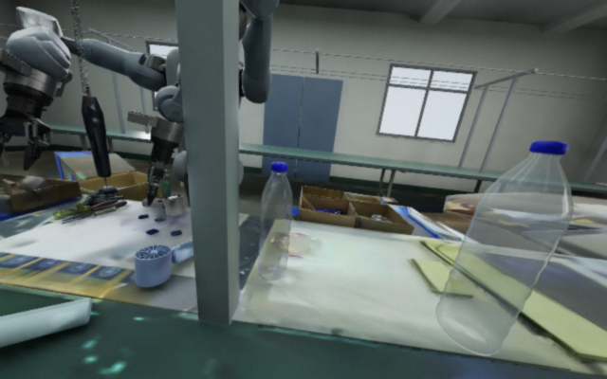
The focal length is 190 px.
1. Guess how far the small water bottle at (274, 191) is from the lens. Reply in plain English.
About 33.8 centimeters from the camera.
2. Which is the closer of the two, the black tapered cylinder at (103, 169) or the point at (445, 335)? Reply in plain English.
Closer: the point at (445, 335)
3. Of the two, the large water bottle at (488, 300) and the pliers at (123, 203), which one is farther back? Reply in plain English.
The pliers is more distant.
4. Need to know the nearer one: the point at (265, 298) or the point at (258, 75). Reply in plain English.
The point at (265, 298) is nearer.
